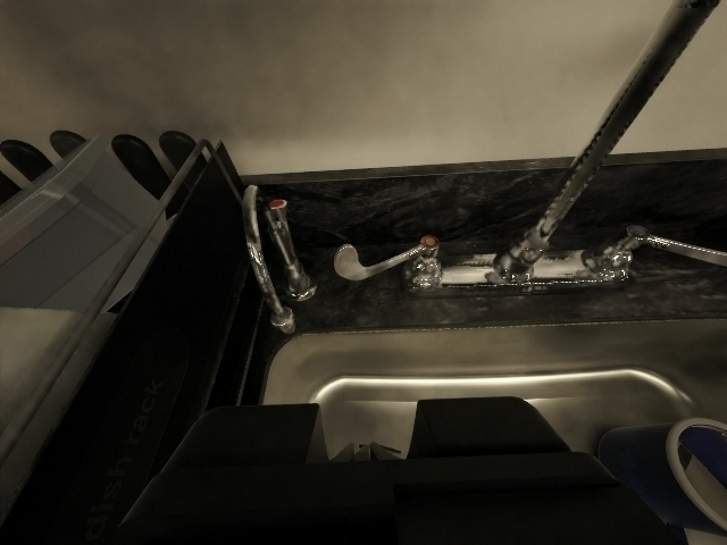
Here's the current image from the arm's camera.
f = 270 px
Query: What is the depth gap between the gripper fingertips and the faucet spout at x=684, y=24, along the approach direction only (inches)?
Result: ~1.8 inches.
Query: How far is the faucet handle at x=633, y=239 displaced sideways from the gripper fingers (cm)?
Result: 26.6 centimetres to the right.
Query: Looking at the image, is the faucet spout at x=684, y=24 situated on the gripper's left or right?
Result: Right.
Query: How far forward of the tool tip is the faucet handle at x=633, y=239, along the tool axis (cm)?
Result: ~13.9 centimetres.
